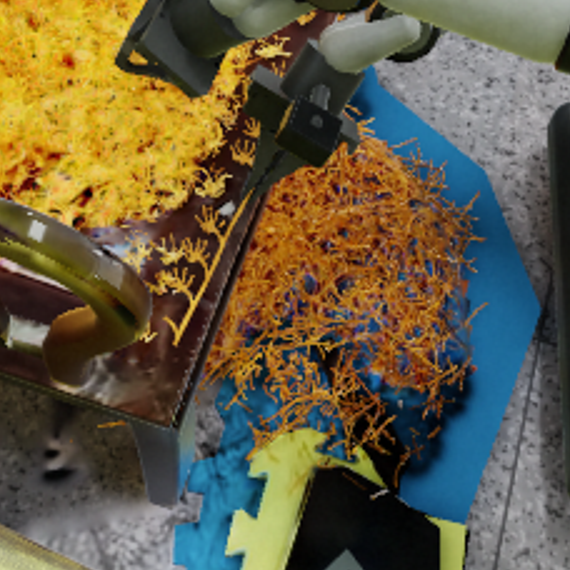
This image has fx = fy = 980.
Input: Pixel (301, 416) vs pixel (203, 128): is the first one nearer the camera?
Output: no
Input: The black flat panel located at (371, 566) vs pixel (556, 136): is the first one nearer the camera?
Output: yes
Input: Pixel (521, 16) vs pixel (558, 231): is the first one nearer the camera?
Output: yes
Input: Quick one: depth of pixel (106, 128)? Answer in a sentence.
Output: The depth is 82.9 cm.
